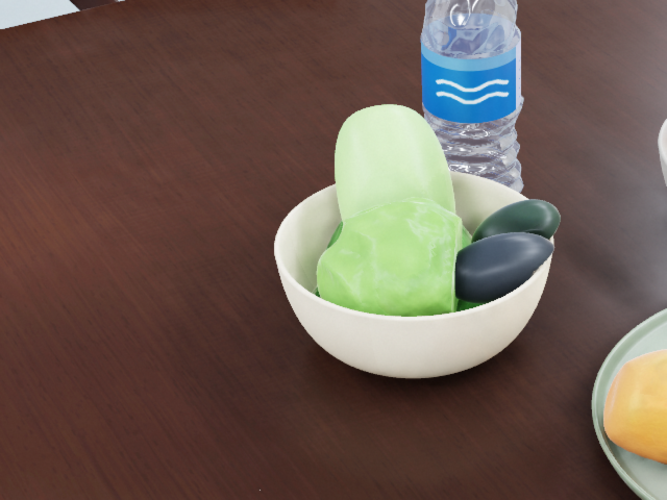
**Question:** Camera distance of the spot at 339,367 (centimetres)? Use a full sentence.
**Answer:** In this image, the depth of the spot at 339,367 is roughly 138 cm.

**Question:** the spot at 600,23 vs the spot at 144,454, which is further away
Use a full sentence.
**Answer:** In this photo, of the spot at 600,23 and the spot at 144,454, the more distant one is the spot at 600,23.

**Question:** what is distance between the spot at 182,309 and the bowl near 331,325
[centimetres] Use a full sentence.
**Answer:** The segment joining the spot at 182,309 and the bowl near 331,325 has a length of 15 cm.

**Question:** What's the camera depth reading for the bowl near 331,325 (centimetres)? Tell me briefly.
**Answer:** The bowl near 331,325 sits 133 cm from the camera.

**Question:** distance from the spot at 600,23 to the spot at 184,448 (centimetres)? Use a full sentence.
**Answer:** The distance of the spot at 600,23 from the spot at 184,448 is about 59 cm.

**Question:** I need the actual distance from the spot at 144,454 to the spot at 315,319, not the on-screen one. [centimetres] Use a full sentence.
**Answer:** A string stretched from the spot at 144,454 to the spot at 315,319 would measure 13 cm.

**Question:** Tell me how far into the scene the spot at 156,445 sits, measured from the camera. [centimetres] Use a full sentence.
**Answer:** The z-distance from the camera to the spot at 156,445 is 132 cm.

